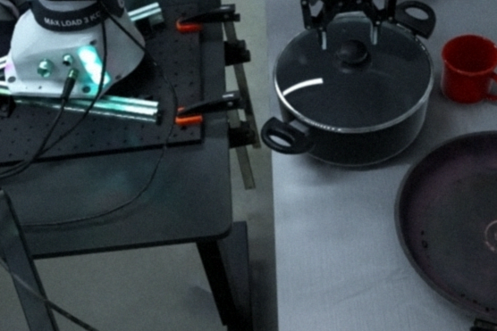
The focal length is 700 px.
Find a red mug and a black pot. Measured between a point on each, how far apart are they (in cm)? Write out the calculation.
Red mug: pixel (481, 61), depth ~ 118.4 cm
Black pot: pixel (348, 147), depth ~ 106.5 cm
Difference across the image ~ 28.3 cm
Depth difference = 118.4 - 106.5 = 11.9 cm
Distance = sqrt(difference across the image**2 + depth difference**2) = sqrt(28.3**2 + 11.9**2) = 30.7 cm
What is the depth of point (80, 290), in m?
2.092
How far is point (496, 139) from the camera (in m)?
1.064
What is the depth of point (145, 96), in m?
1.103
